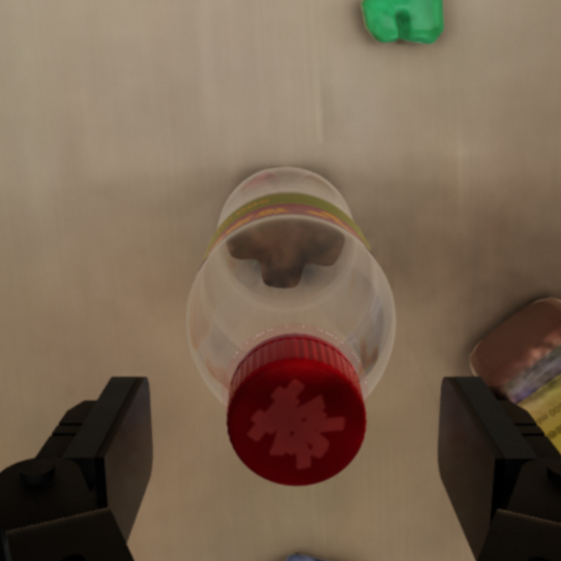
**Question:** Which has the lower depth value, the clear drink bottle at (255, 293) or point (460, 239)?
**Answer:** clear drink bottle at (255, 293)

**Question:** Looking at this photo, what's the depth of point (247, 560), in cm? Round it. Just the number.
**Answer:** 43

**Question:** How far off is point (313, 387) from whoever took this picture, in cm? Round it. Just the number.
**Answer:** 15

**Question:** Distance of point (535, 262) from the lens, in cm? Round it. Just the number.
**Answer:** 39

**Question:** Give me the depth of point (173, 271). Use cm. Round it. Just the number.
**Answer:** 39

